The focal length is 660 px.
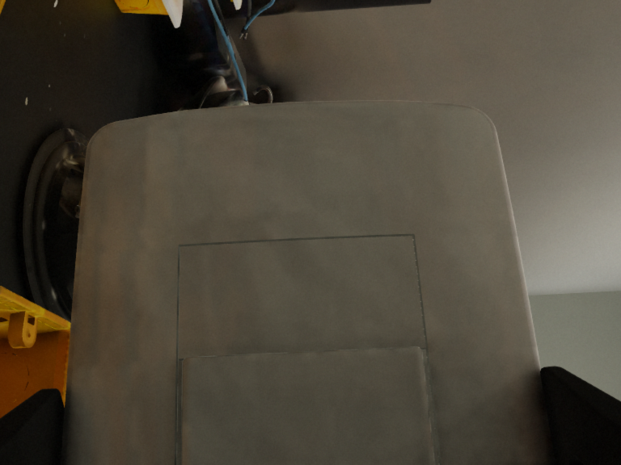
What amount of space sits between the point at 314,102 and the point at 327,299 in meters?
0.040

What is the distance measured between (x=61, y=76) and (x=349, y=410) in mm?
376

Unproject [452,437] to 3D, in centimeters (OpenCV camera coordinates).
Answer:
(2.2, 3.2, 10.5)

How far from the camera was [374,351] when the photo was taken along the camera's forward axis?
0.108 m

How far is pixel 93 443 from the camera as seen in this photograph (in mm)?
105

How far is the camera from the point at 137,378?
108 mm

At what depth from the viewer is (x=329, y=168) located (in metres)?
0.121

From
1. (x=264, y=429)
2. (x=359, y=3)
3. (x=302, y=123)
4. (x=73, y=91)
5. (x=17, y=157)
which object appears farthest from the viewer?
(x=359, y=3)

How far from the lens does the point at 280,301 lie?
0.366 ft

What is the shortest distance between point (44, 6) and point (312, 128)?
34.2 cm

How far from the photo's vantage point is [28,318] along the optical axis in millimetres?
278

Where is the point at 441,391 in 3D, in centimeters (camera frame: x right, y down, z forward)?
(2.1, 2.6, 10.7)

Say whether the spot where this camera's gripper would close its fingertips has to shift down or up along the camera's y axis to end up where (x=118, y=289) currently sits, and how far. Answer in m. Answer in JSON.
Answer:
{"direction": "up", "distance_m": 0.020}

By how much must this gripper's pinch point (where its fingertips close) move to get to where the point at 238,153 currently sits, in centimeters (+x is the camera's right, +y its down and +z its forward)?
(-1.2, -4.4, 0.9)

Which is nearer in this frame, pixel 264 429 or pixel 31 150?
pixel 264 429

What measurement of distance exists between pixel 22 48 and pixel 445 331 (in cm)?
34.2

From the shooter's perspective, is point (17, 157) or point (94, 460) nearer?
point (94, 460)

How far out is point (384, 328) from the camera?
11.0 cm

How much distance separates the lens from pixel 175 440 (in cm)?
10.4

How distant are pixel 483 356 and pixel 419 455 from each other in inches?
0.78

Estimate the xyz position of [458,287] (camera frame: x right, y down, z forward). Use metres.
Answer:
(0.025, 0.009, 0.114)

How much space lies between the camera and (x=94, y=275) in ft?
0.378

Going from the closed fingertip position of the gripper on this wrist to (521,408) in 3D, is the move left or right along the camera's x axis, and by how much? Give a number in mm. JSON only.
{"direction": "right", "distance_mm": 36}

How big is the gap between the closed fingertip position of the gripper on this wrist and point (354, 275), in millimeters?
24

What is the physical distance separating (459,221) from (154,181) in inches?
2.20

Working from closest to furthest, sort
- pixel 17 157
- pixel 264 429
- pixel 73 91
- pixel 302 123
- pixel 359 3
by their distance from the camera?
pixel 264 429, pixel 302 123, pixel 17 157, pixel 73 91, pixel 359 3

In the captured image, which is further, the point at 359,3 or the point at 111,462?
the point at 359,3
